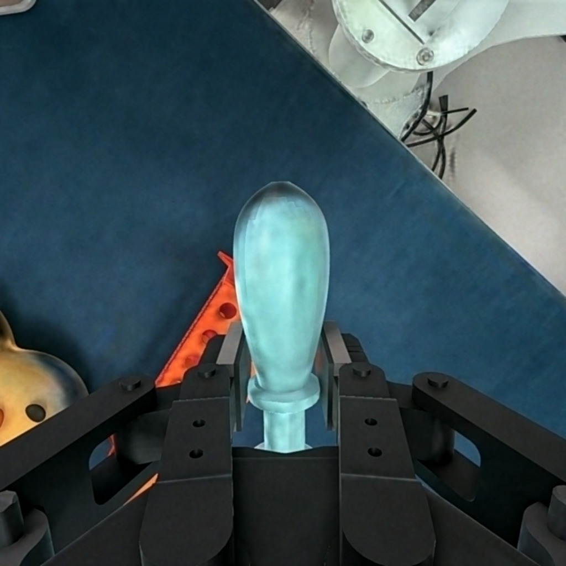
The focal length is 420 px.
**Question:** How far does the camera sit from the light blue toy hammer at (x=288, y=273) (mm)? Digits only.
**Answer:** 122

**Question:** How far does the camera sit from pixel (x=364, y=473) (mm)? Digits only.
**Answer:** 69

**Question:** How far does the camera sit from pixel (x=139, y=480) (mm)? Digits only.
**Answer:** 105

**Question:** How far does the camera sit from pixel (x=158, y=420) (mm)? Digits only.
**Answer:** 105

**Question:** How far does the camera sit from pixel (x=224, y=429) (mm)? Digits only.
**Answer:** 81

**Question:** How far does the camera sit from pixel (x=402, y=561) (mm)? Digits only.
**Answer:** 51

